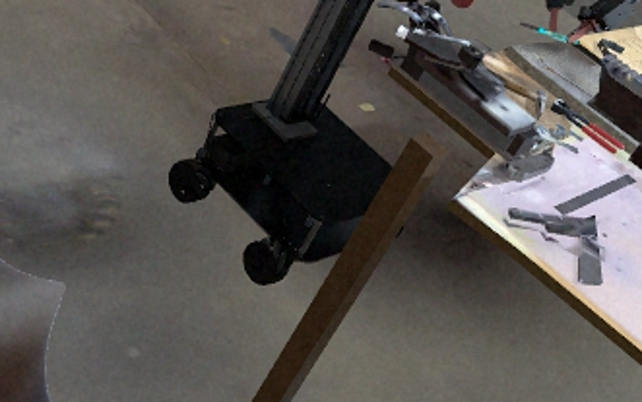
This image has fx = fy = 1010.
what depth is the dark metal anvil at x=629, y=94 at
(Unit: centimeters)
272 centimeters.
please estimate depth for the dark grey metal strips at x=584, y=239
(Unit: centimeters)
218 centimeters.
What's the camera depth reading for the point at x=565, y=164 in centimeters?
246 centimeters.
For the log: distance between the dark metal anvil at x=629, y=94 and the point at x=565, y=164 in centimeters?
40 centimeters.
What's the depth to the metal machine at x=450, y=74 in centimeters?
236 centimeters.
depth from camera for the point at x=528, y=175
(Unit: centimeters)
228 centimeters.
